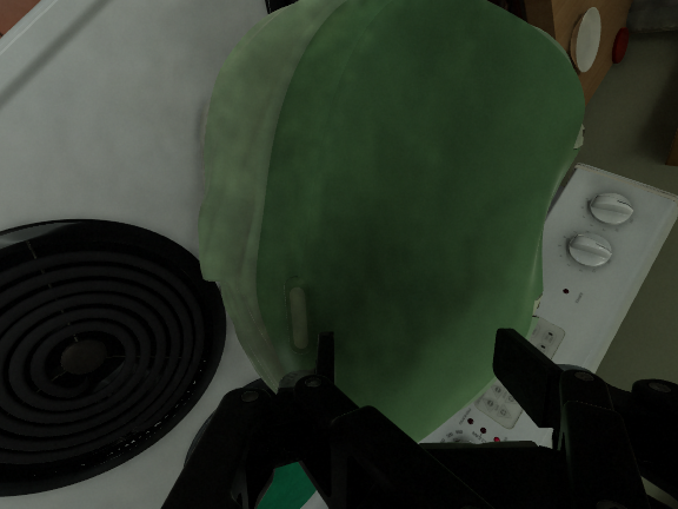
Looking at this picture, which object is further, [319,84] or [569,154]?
[569,154]

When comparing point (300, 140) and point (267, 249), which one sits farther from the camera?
point (267, 249)

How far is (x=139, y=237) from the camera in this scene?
0.973 ft

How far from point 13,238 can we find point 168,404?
0.205m

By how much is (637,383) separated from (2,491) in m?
0.432

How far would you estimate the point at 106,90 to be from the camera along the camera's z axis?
0.258 meters

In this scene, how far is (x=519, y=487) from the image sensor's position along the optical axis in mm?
76

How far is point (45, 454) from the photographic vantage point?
0.298 meters

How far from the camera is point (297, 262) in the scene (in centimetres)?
16.2

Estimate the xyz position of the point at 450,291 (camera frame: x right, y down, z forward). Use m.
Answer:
(0.061, 0.020, 0.198)

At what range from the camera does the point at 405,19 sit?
0.463 ft

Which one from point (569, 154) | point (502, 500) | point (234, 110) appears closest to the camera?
point (502, 500)

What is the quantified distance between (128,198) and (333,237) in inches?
8.44

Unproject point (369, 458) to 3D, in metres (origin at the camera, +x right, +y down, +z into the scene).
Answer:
(0.006, 0.043, 0.076)

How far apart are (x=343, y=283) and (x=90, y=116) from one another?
0.757ft

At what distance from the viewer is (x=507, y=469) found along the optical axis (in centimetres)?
8.1

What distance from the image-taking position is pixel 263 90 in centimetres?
16.3
